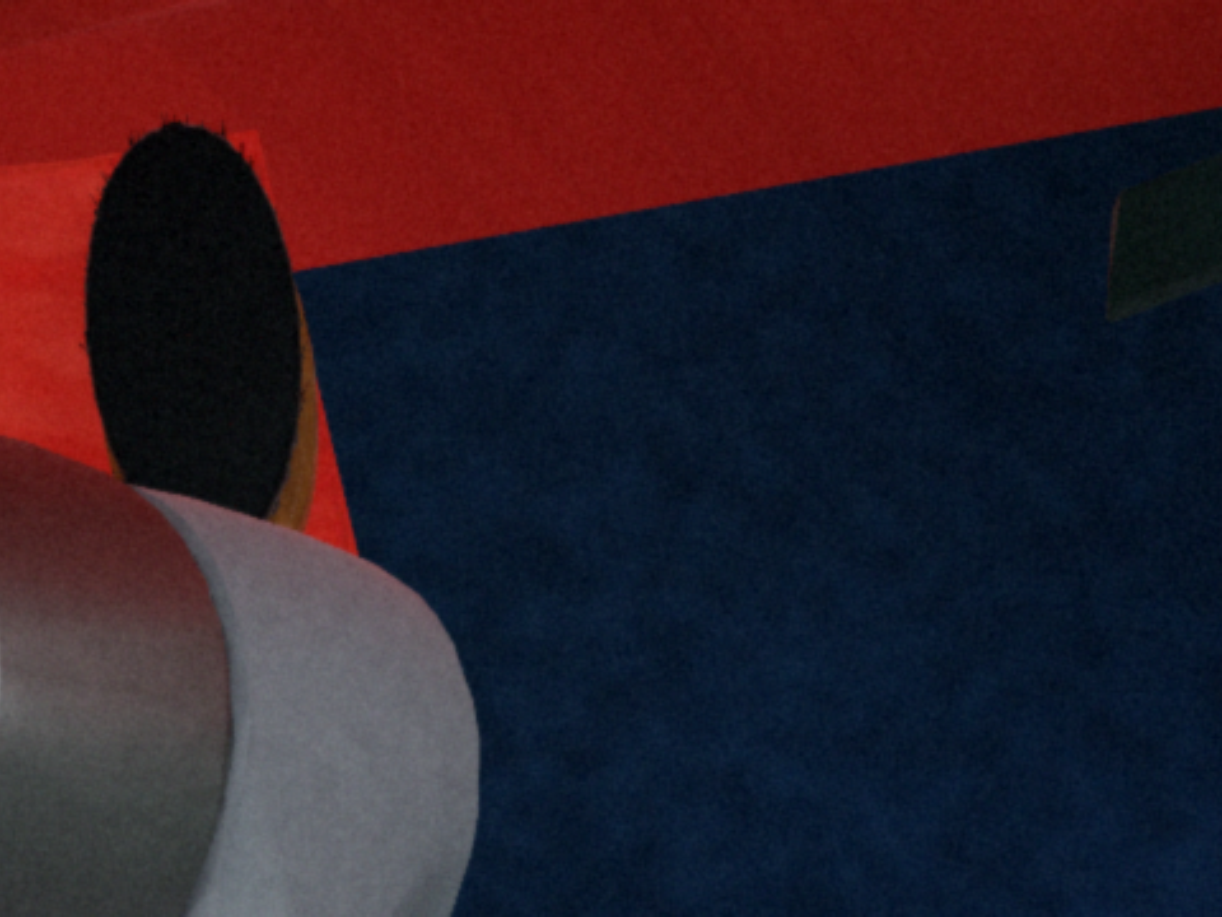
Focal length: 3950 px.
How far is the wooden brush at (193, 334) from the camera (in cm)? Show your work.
Actual size ≈ 6.6 cm
Edges: (89, 358), (302, 310)
Size in the image = √((302 - 89)² + (358 - 310)²) = 218 px
Depth = focal length · actual size / size in the image = 3950 · 6.6 / 218 = 119.6 cm
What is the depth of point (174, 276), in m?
1.194
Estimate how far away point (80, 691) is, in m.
0.585
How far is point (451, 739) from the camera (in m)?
0.640
